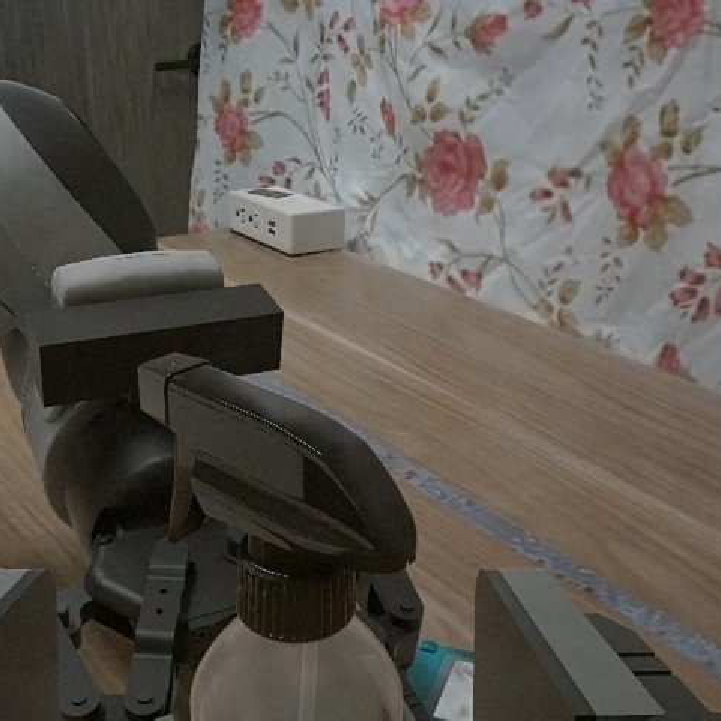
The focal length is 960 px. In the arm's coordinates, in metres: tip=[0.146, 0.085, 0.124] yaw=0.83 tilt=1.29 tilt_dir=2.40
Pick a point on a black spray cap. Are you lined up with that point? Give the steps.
Black spray cap: at (326, 497)
Where the gripper would land if lowered vertically: below the image
Gap right in the image: about 0.010 m
Gap up in the image: about 0.118 m
Image right, in the arm's axes = (cos(yaw), sin(yaw)) = (cos(0.83), sin(0.83)) = (0.675, 0.738)
Image up, in the arm's axes = (-sin(yaw), cos(yaw)) = (-0.738, 0.675)
Move = gap right * image right + gap up * image up = 0.010 * (0.675, 0.738) + 0.118 * (-0.738, 0.675) = (-0.080, 0.087) m
Goal = tip + move = (0.146, 0.085) + (-0.080, 0.087) = (0.066, 0.172) m
Length of the move = sqrt((-0.080)^2 + 0.087^2) = 0.118 m
Lined up (within 0.02 m)? 0.118 >= 0.02, so no
